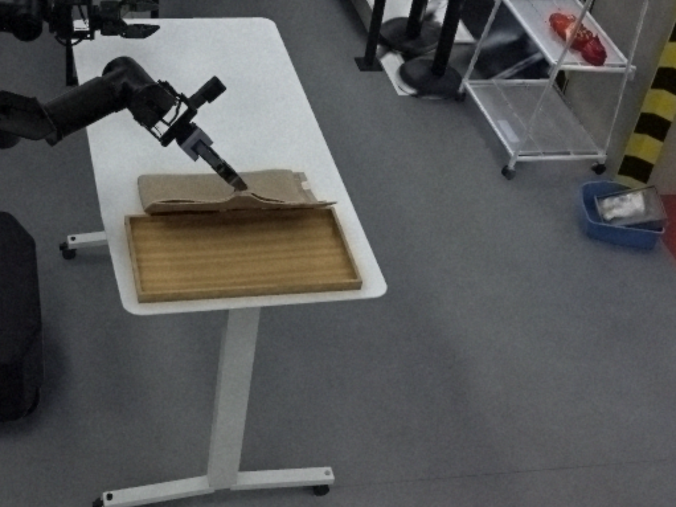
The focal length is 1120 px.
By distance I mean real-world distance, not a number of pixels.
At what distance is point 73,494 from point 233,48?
50.41 inches

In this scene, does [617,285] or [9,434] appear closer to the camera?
[9,434]

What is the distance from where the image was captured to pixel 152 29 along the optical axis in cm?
274.5

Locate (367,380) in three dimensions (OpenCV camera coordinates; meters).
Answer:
(0.086, 0.377, 3.332)

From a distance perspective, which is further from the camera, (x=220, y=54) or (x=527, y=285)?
(x=527, y=285)

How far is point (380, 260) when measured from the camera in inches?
148.77

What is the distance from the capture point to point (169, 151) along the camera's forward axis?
2.714 metres

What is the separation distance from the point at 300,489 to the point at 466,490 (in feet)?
1.507

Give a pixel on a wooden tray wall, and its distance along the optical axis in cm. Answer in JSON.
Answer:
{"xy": [131, 217], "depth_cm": 246.6}

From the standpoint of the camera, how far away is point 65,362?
319.3 cm

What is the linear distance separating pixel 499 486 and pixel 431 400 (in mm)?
343

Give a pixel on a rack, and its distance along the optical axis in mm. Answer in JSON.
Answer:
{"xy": [537, 107], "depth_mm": 4088}

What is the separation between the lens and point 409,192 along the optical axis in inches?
161.59

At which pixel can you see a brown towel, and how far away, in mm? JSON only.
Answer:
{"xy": [266, 183], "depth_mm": 2654}

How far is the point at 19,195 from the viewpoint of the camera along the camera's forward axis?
3.740 m

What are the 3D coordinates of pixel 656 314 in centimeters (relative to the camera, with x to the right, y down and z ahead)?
(106.2, 20.4, 379.0)

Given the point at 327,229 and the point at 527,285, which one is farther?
the point at 527,285

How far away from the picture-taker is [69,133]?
2.134 metres

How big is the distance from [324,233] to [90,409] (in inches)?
38.01

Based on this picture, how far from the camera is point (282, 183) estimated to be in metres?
2.664

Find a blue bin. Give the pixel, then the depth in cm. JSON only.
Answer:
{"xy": [590, 223], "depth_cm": 400.9}
